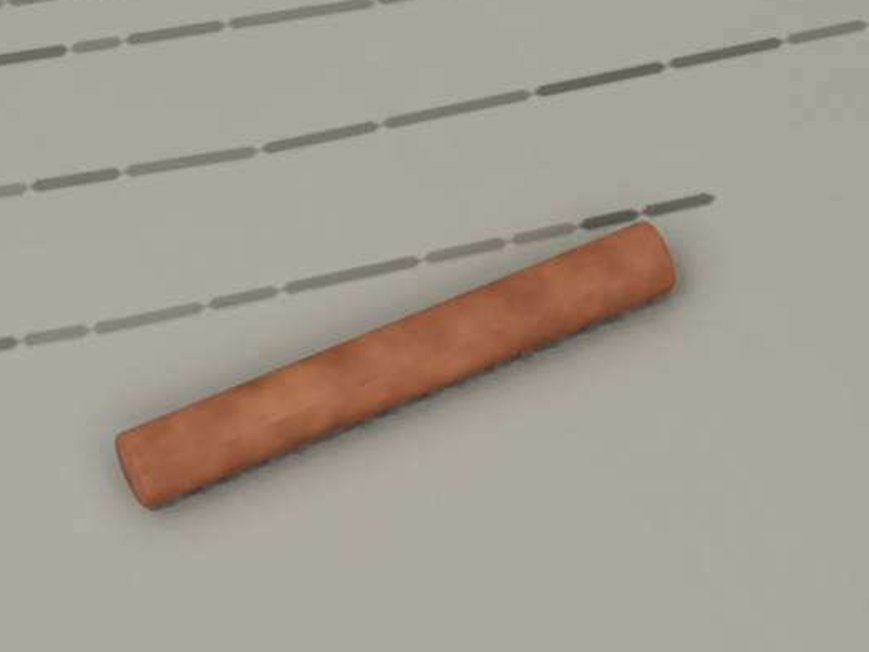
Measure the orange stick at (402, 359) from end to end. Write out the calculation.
Actual span: about 8.6 cm
Endpoints: (123, 474), (668, 251)
Apparent span = sqrt((668 - 123)^2 + (474 - 251)^2) = 589 px
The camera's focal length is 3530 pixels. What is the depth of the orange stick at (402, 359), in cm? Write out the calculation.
Depth = focal length * actual span / apparent span = 3530 * 8.6 / 589 = 51.5 cm
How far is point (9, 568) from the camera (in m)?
0.492
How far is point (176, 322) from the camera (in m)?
0.517
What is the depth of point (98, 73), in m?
0.545
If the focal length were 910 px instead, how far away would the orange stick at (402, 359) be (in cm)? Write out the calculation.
Depth = focal length * actual span / apparent span = 910 * 8.6 / 589 = 13.3 cm
